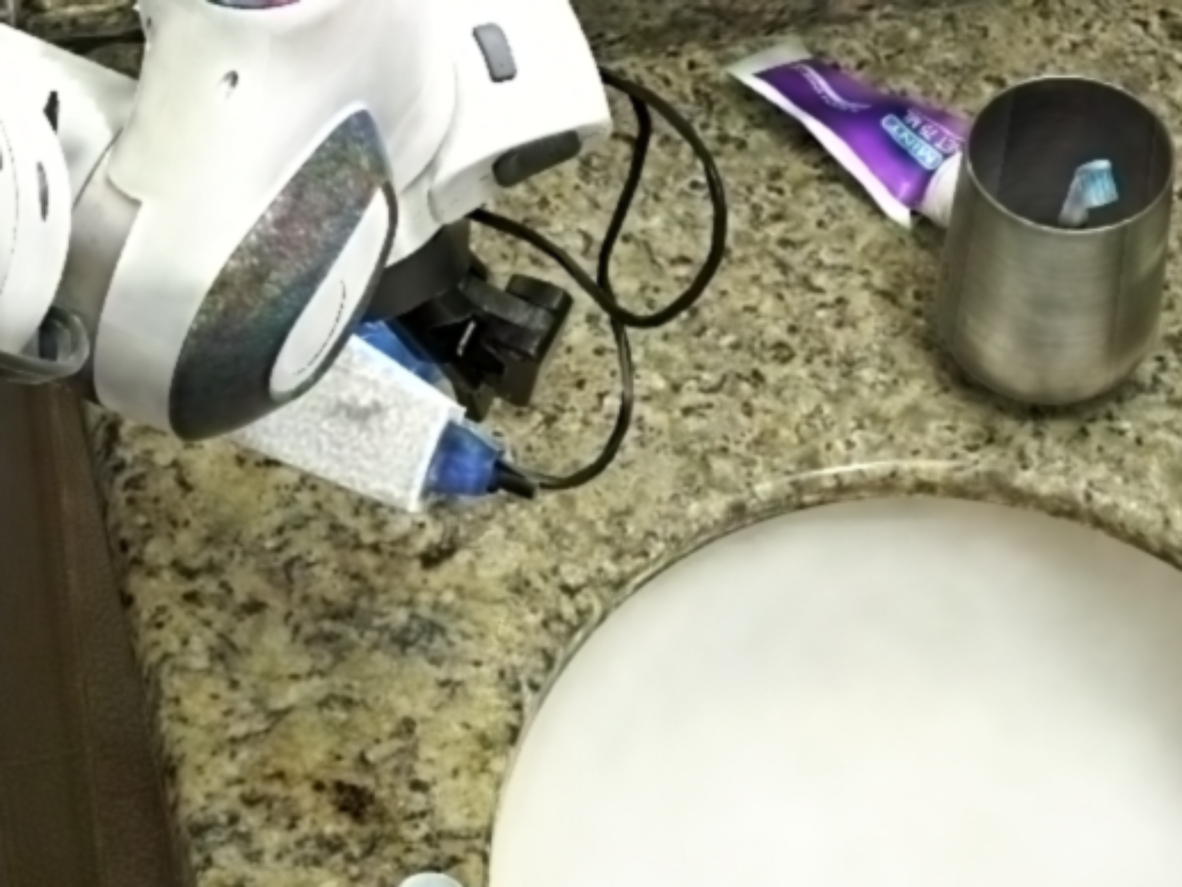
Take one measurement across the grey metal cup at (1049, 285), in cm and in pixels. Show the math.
Real size ≈ 12.4 cm
Opposite edges: (1037, 401), (1073, 75)
Apparent size = √((1073 - 1037)² + (401 - 75)²) = 328 px
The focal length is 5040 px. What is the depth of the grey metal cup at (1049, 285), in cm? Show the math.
Depth = focal length × real size / apparent size = 5040 × 12.4 / 328 = 190.5 cm
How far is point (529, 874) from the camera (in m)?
1.88
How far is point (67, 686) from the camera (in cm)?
230.3
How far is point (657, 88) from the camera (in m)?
2.03
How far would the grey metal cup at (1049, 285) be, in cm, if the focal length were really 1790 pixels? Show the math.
Depth = focal length × real size / apparent size = 1790 × 12.4 / 328 = 67.7 cm
